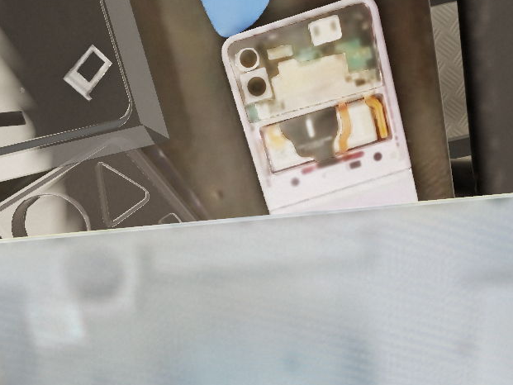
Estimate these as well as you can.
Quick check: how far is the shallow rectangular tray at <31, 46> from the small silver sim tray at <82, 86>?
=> ~1.1 inches
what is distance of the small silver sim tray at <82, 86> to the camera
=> ~9.1 inches
